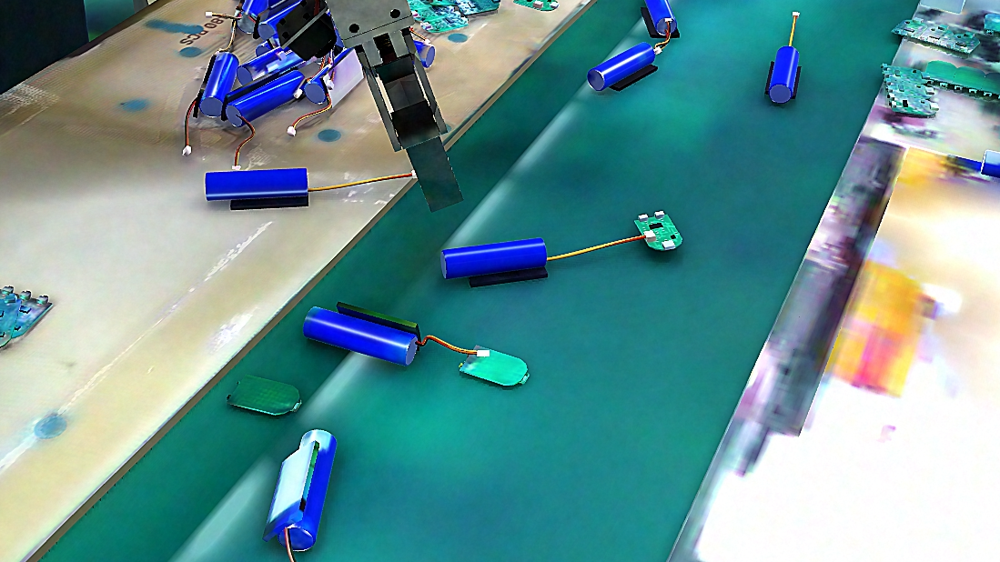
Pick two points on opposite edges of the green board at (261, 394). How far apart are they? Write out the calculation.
True size ≈ 3.8 cm
Endpoints: (235, 388), (300, 404)
Size in pixels = √((300 - 235)² + (404 - 388)²) = 67 px
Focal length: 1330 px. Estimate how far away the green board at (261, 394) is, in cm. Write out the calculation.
Depth = focal length × true size / size in pixels = 1330 × 3.8 / 67 = 75.4 cm
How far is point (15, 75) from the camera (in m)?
1.26
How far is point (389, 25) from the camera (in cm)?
71.1
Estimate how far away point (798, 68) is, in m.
1.14
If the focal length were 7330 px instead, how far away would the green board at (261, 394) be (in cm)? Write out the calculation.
Depth = focal length × true size / size in pixels = 7330 × 3.8 / 67 = 415.7 cm
